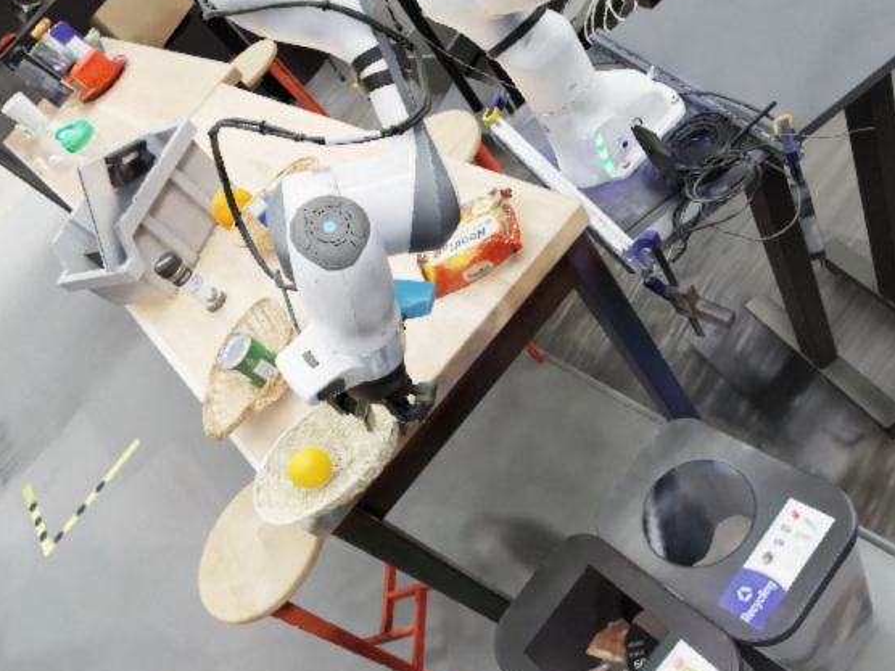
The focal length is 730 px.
From the camera's point of view, is the stool at 261,563 or the orange fruit at 321,469 farther away?
The stool.
How far does the dark gray recycling bin at 779,528 lie from the point of view of this shot?
~113.6 cm.
Would a ruler show the dark gray recycling bin at 779,528 as wider than 39 cm? Write 1 for yes and 0 for no.
0
